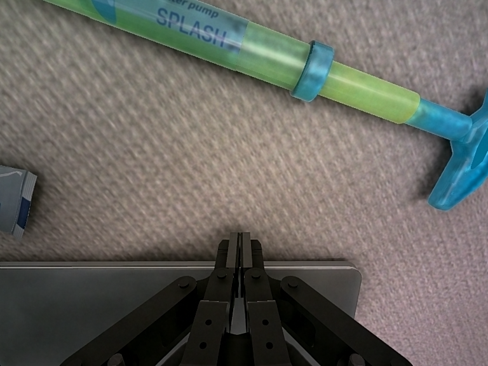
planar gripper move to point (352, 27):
Right 7cm, then up 13cm.
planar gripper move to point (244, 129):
Right 0cm, then up 8cm.
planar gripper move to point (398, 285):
Right 13cm, then down 5cm.
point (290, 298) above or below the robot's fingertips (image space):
Below.
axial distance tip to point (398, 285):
2cm.
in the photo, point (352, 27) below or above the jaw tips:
Above.
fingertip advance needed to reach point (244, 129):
3cm.
